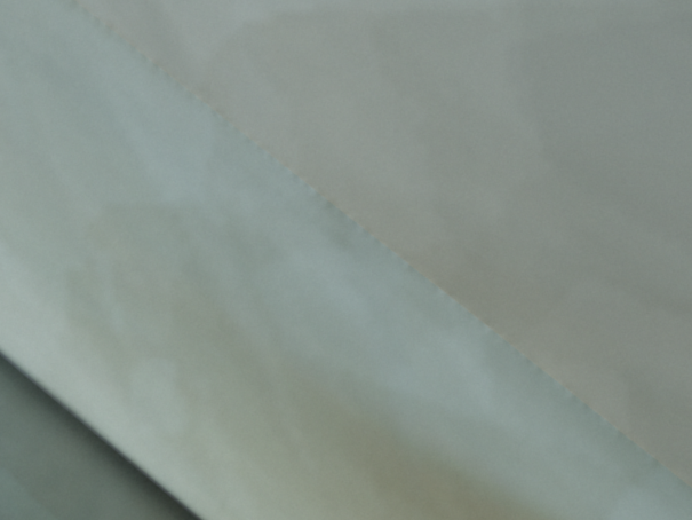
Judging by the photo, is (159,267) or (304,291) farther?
(159,267)

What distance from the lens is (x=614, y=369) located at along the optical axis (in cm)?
9.6

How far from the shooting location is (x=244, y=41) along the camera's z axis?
10.3 centimetres

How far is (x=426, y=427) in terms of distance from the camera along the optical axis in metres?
0.178

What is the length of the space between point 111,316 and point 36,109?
0.061 metres

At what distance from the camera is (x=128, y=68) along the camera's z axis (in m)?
0.166

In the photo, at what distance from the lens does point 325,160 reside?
0.352 ft

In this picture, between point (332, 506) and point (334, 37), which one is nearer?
point (334, 37)

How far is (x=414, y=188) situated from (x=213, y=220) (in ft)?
0.278

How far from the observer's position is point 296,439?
0.227m

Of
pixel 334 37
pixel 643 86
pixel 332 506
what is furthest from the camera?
pixel 332 506

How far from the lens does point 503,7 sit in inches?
2.99

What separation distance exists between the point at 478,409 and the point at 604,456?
0.79 inches

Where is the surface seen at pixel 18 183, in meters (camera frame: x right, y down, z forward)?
(-0.051, -0.012, 0.239)

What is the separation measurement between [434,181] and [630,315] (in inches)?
0.63

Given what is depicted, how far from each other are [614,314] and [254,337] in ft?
0.386

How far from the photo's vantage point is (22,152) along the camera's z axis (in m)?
0.225

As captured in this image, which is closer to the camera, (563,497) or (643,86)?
(643,86)

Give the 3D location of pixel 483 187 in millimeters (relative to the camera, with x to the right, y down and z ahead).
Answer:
(8, -4, 92)

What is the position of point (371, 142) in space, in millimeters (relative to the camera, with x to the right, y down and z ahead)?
(2, -8, 99)

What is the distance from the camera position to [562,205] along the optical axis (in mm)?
86

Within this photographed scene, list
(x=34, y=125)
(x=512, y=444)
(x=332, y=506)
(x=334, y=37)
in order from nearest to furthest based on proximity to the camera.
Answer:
(x=334, y=37) → (x=512, y=444) → (x=34, y=125) → (x=332, y=506)

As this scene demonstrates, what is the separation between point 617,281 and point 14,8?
113 millimetres
